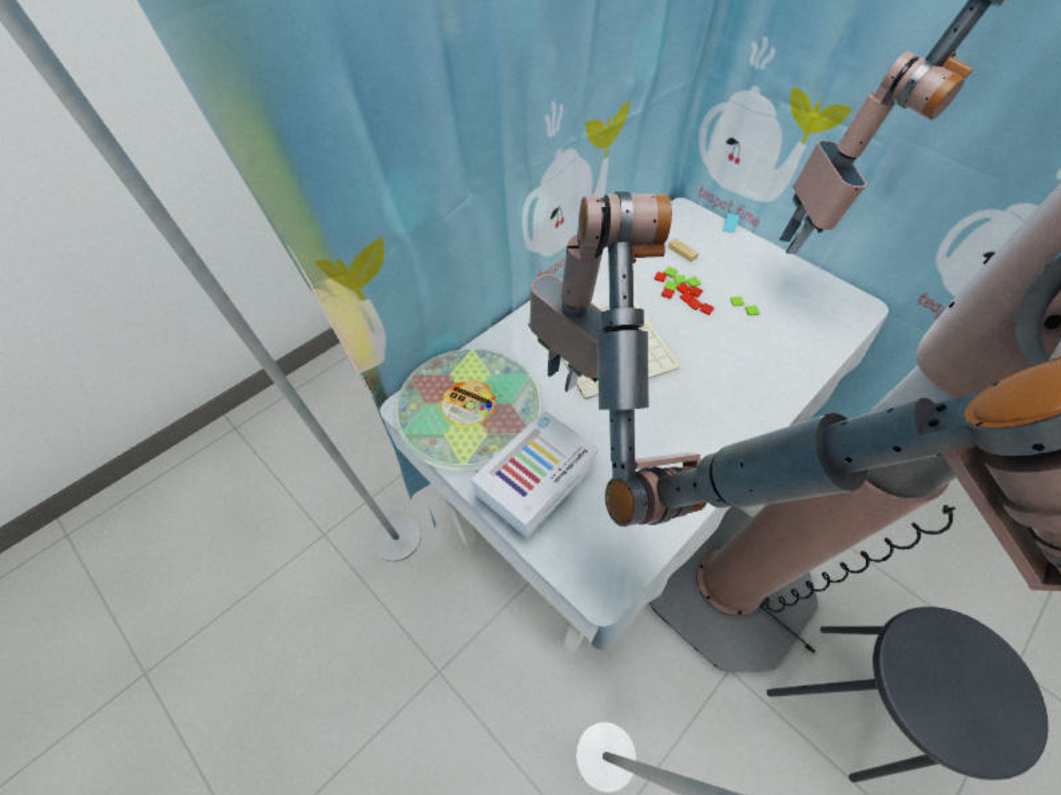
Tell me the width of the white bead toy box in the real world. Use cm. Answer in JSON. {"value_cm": 13.2}
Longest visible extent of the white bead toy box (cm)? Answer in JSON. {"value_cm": 19.5}
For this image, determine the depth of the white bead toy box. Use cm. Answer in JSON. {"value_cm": 78.4}
